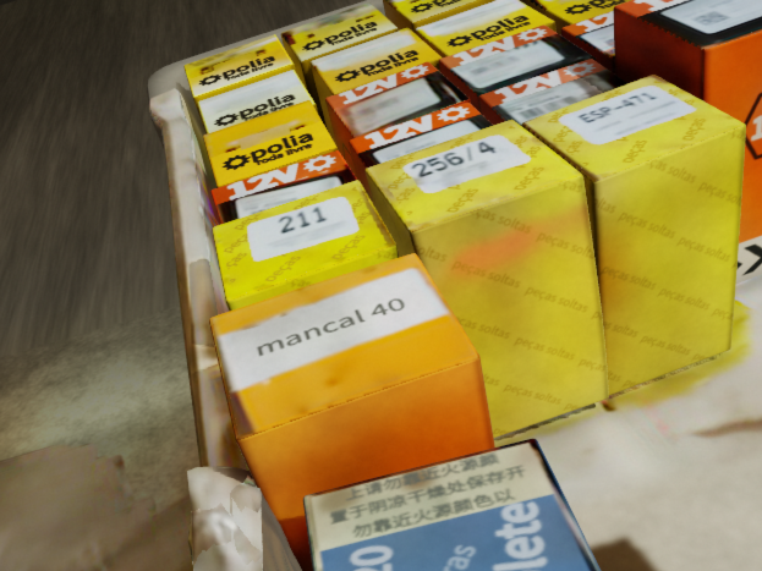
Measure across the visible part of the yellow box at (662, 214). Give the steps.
Real span ≈ 10.8 cm
Edge pixels: (621, 87), (709, 356)
Span in pixels = sqrt((709 - 621)^2 + (356 - 87)^2) = 283 px
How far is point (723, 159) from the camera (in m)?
0.28
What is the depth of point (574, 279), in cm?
29.1
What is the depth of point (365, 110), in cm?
39.1
